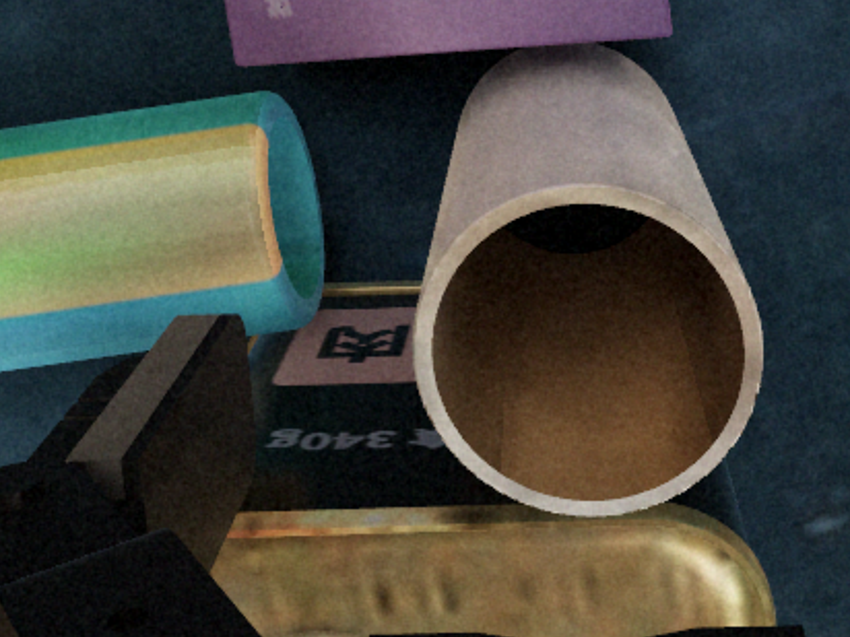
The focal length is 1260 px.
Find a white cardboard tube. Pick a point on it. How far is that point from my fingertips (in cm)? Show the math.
Where the fingertips would meet: at (579, 367), depth ≈ 15.5 cm
White cardboard tube: at (619, 363), depth ≈ 20.7 cm
Forward = object depth − fingertip depth = 20.7 − 15.5 = 5.2 cm
Right of the fingertips ≈ 0.6 cm
Down from the fingertips ≈ 0.8 cm
Distance = √(forward² + right² + down²) = √(5.2² + 0.6² + 0.8²) = 5.3 cm
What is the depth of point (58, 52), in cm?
24.6
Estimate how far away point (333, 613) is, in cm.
17.7
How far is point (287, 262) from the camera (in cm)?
24.5
